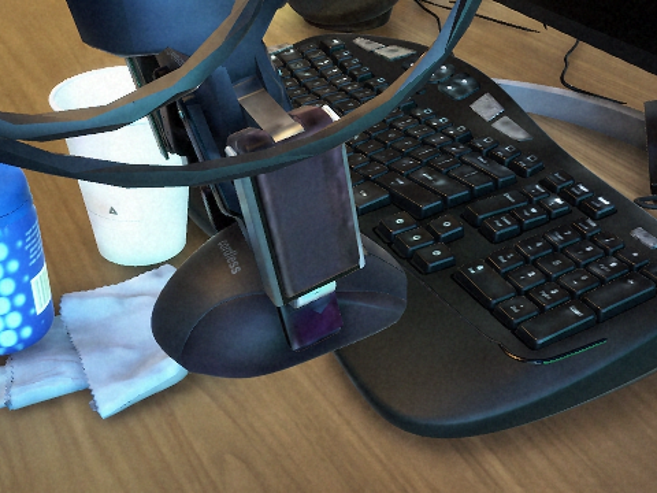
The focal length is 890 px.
### Tell me how far it is between the blue gum bottle at (15, 314) and the cloth at (110, 341).
5.2cm

### What's the extra depth of the blue gum bottle at (15, 314) beyond pixel (282, 274)?
20.4cm

### Is the distance from the camera to pixel (173, 229) greater than the distance to the cloth at (110, 341)?
yes

### how much further back is pixel (188, 241) compared to pixel (271, 367)
26.6cm

